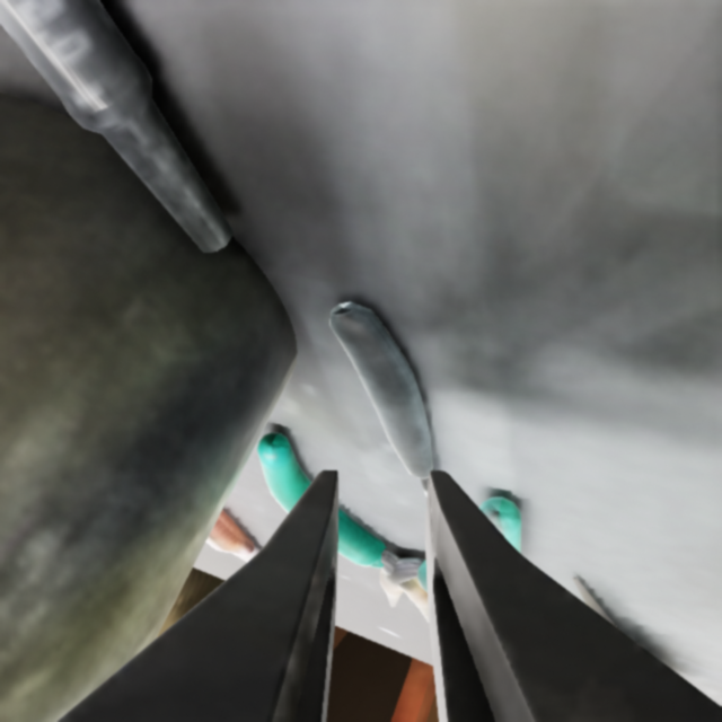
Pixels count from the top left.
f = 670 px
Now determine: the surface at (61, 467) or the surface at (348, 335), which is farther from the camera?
The surface at (348, 335)
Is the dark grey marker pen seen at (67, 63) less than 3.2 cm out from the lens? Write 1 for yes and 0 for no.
0
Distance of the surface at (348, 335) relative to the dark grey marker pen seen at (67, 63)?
5.7 cm
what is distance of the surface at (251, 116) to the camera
9.0 cm
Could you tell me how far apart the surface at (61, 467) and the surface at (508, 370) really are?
7.0 cm
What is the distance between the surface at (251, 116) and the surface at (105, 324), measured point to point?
3.6 cm
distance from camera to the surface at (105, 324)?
9.6 cm
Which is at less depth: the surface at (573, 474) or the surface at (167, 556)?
The surface at (167, 556)
